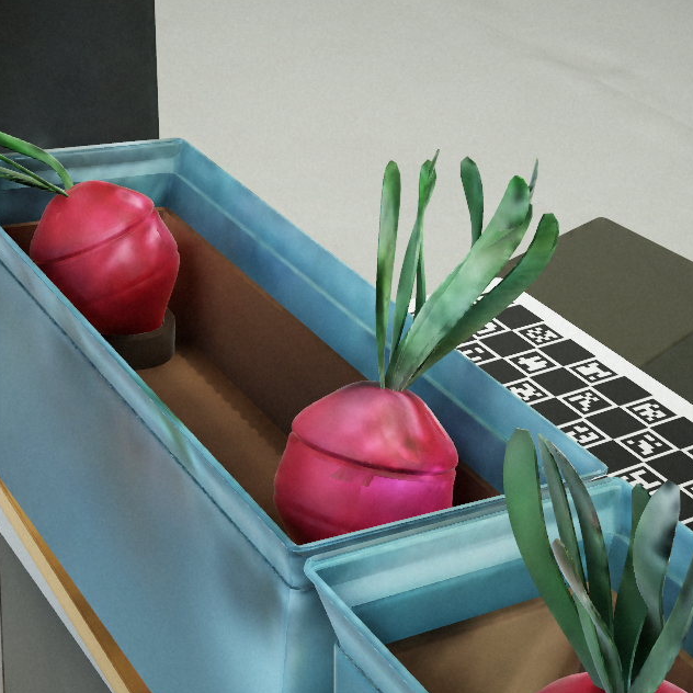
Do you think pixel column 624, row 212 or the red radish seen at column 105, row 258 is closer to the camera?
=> The red radish seen at column 105, row 258.
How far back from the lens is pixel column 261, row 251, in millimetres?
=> 549 millimetres.
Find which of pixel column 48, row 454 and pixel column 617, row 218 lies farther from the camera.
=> Pixel column 617, row 218.
